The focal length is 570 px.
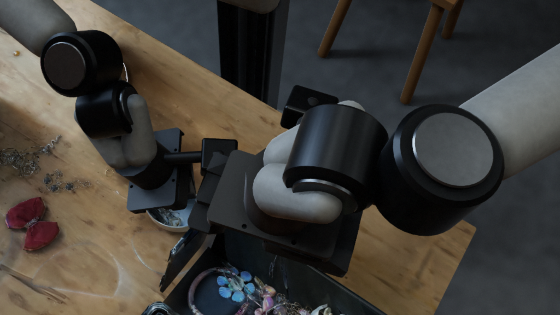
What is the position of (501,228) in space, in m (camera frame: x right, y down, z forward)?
(0.627, 0.202, 1.616)

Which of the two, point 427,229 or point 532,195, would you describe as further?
point 532,195

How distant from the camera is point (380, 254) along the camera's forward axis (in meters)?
0.786

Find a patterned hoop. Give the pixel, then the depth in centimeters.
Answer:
(192, 304), 64.9 centimeters

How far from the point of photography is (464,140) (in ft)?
1.031

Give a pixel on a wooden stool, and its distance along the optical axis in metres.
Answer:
(437, 6), 1.425 metres

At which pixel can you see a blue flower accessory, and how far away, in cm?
(223, 291), 67.0 cm

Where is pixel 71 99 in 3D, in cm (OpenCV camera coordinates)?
(-31.2, -8.7, 85.6)

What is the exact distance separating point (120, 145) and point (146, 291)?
21.8 cm

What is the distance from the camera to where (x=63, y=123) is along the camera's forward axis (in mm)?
838

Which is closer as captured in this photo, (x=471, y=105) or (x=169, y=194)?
(x=471, y=105)

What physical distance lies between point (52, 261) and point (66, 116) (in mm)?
218

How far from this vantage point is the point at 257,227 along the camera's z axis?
1.440 feet

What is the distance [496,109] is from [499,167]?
0.128 feet

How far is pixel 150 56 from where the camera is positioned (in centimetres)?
89.6

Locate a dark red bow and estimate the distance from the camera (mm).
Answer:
(36, 238), 753 mm

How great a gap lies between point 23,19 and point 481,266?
4.454 ft

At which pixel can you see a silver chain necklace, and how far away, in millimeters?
[46, 153], 811 millimeters

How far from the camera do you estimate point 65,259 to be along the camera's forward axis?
0.755 m

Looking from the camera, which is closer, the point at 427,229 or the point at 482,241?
the point at 427,229

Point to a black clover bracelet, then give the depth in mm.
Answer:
(54, 189), 792 mm

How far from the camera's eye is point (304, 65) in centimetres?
180.4

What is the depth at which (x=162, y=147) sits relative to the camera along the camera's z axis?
0.672 m
